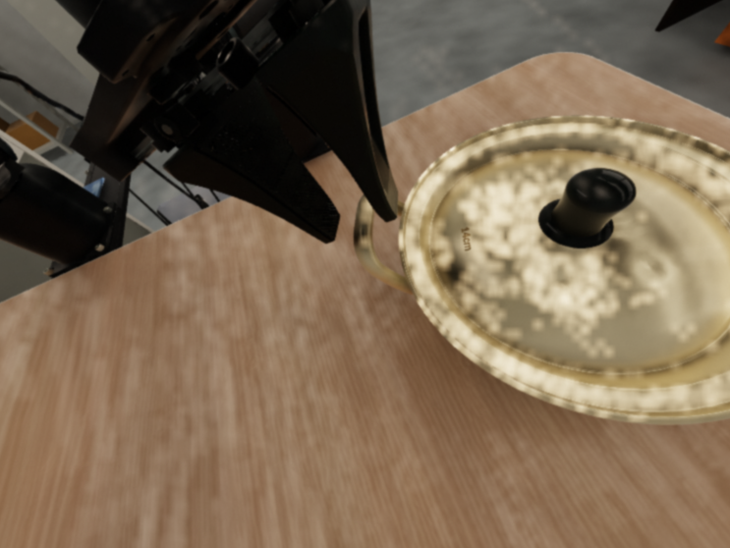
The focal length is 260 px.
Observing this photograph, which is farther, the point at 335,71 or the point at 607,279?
the point at 607,279

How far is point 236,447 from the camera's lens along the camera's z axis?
17.9 cm

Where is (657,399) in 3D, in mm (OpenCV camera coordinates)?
(102, 44, 92)

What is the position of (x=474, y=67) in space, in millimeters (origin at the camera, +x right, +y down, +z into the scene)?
(658, -1251, 1567)

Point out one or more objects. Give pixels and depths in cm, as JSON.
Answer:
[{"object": "gold pot lid", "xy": [605, 301], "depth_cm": 10.8}]

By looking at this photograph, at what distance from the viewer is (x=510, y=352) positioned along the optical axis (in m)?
0.111

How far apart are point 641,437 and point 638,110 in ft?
0.901

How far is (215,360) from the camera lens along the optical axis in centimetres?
21.2

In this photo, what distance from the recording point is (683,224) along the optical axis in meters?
0.116

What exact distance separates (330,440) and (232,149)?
0.570 feet

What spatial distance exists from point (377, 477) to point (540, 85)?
1.288ft

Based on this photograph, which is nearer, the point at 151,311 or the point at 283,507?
the point at 283,507

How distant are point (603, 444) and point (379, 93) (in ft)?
6.436

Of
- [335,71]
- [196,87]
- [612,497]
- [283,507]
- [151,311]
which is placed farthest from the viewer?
[151,311]

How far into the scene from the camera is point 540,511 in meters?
0.135

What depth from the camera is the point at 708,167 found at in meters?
0.127

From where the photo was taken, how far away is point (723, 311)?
10.3 centimetres

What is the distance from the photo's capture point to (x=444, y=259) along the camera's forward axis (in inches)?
5.44
